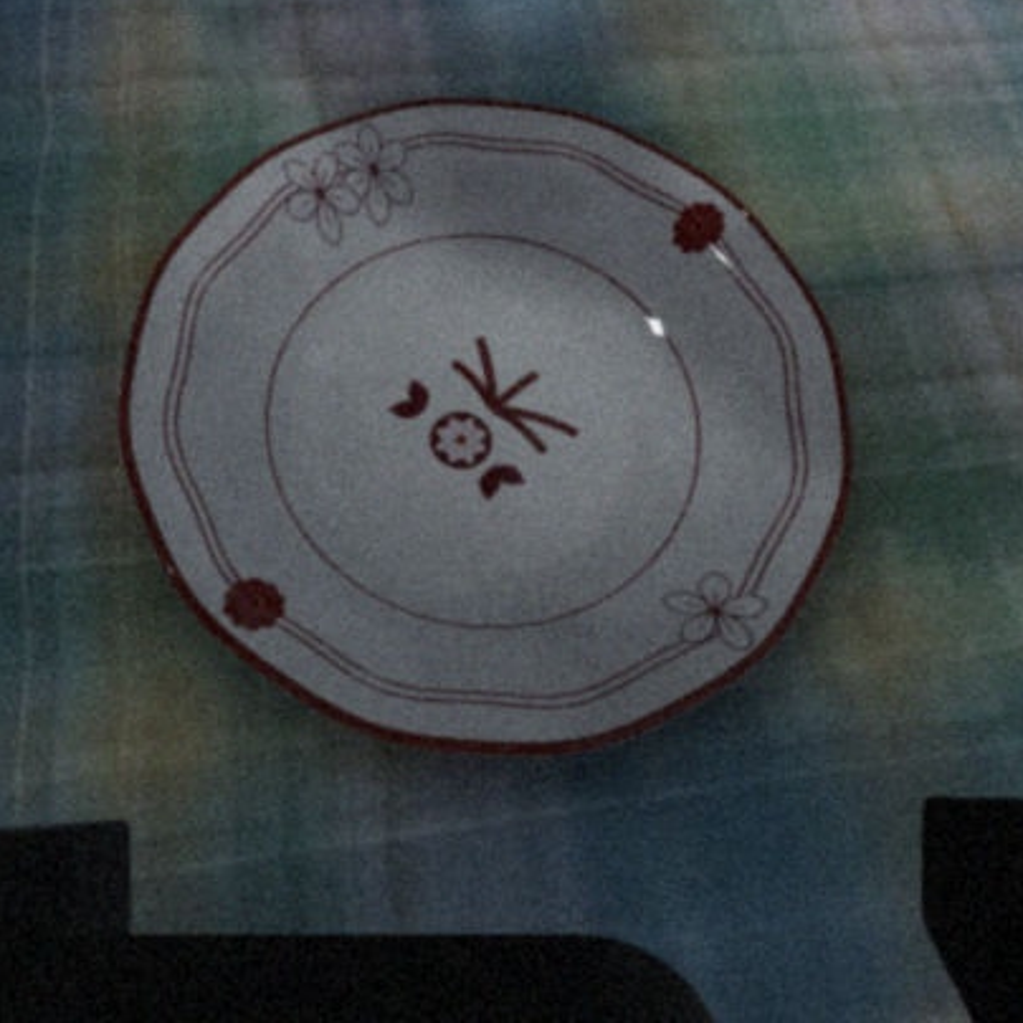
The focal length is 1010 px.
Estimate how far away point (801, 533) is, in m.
0.245
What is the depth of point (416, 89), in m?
0.338
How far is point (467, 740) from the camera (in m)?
0.215
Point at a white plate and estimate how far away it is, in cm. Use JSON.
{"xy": [416, 327], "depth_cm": 29.0}
